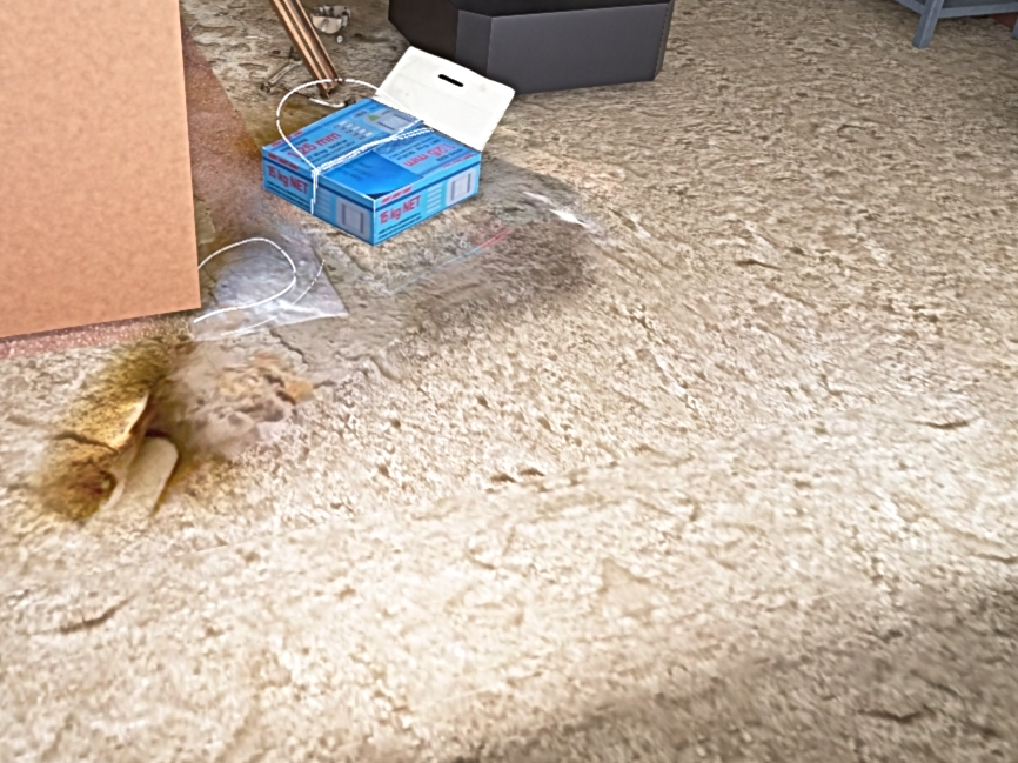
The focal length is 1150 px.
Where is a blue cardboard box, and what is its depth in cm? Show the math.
Position in the image: (330, 178)
Opposite edges: (307, 212), (498, 82)
Span in the image = √((498 - 307)² + (212 - 82)²) = 231 px
Actual span ≈ 52.2 cm
Distance from the camera = focal length × actual span / span in the image = 1150 × 52.2 / 231 = 259.9 cm
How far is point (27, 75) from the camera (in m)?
1.742
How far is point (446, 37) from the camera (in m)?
2.854
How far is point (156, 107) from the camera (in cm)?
184.4
